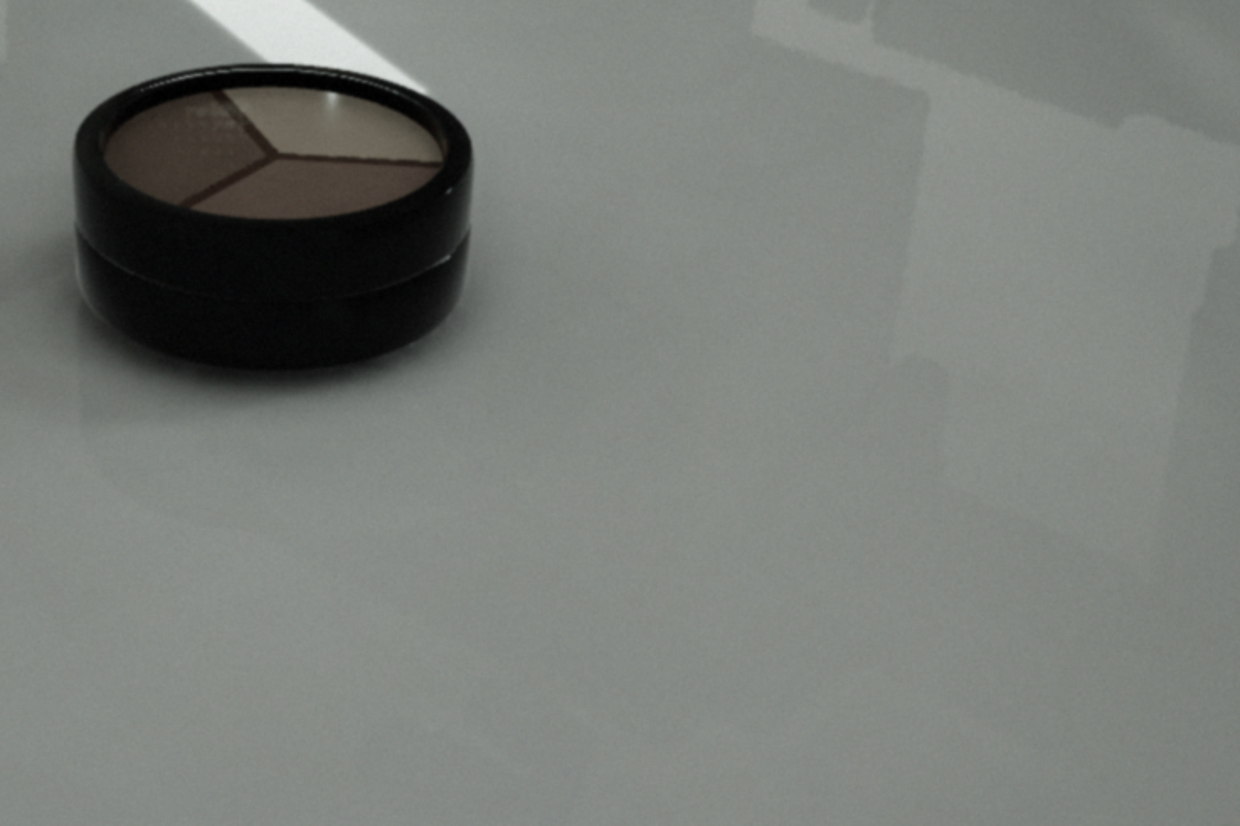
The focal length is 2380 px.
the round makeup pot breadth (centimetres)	4.8
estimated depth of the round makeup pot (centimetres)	29.6
